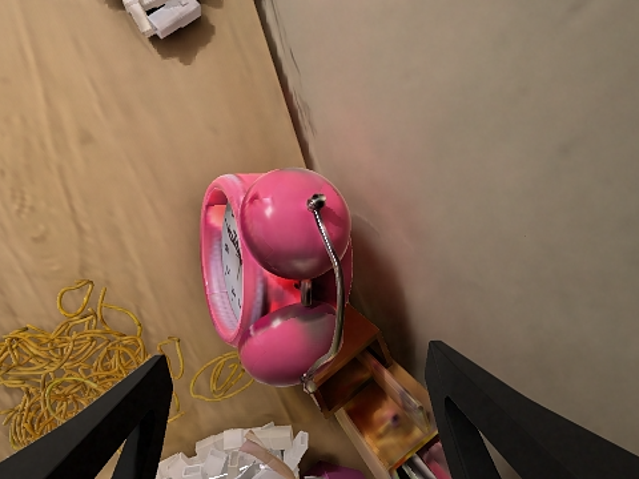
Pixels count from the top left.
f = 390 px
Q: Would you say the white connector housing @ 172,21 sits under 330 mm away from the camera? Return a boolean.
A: true
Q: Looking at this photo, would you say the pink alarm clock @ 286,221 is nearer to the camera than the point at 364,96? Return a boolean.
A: true
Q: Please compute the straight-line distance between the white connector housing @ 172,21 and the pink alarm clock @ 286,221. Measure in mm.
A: 139
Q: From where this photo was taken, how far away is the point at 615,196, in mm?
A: 90
